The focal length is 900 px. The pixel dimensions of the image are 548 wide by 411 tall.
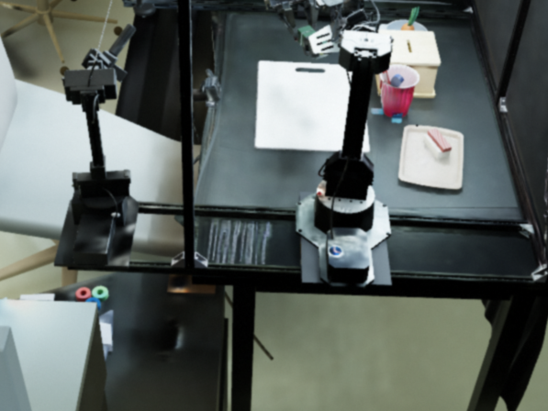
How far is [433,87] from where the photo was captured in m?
2.354

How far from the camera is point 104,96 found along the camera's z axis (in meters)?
1.719

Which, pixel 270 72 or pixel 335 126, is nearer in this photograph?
pixel 335 126

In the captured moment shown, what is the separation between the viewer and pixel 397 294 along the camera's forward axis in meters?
1.987

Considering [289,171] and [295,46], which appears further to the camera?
[295,46]

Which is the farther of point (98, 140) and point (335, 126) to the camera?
point (335, 126)

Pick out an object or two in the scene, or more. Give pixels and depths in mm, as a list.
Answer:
- tray (425,167): 2163 mm

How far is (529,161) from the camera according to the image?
209.0 centimetres

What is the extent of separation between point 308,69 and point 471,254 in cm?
74.8

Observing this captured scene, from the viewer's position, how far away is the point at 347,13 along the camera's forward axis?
2.584 metres

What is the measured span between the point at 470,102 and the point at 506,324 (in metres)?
0.630

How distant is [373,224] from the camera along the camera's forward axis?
196.3 cm

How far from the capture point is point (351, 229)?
1.883m

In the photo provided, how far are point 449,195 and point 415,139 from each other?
20.4 cm

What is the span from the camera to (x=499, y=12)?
2384 millimetres

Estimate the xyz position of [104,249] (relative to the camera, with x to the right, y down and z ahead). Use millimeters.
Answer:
(-348, 89, 1854)

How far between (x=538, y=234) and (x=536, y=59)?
15.88 inches

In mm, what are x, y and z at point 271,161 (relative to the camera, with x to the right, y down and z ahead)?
(-7, -107, 2163)
